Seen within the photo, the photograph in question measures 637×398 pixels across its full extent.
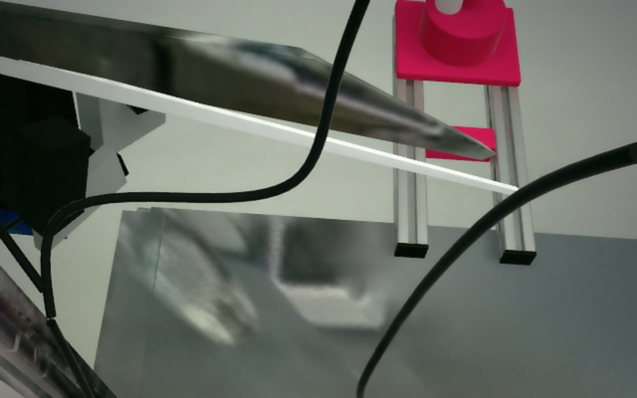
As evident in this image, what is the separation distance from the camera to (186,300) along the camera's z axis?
2.351ft

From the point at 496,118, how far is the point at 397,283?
0.706 ft

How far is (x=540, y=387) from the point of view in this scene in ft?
2.275

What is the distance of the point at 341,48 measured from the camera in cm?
20.7

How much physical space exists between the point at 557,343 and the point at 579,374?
0.108 ft

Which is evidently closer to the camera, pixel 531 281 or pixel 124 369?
pixel 124 369

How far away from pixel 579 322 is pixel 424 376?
0.161 m

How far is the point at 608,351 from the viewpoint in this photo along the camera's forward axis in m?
0.714

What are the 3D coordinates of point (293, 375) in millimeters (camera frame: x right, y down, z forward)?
(-23, 158, 686)

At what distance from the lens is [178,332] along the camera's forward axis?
0.700m

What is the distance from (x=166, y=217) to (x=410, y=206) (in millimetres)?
242

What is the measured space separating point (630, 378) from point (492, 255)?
167 millimetres

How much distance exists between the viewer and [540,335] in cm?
71.8

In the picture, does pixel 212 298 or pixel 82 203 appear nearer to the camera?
pixel 82 203

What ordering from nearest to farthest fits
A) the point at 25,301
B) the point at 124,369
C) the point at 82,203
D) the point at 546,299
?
the point at 82,203 → the point at 25,301 → the point at 124,369 → the point at 546,299

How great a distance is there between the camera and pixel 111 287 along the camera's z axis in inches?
28.31

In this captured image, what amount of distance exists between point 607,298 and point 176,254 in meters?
0.418

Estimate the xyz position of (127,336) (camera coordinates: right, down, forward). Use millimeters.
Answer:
(-173, 125, 696)

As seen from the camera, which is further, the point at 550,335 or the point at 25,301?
the point at 550,335

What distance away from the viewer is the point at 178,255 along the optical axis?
74.0 centimetres

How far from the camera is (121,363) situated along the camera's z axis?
68.3 centimetres

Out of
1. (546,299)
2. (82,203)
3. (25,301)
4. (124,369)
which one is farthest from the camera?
(546,299)

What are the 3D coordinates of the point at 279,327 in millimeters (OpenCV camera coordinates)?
(-36, 119, 708)
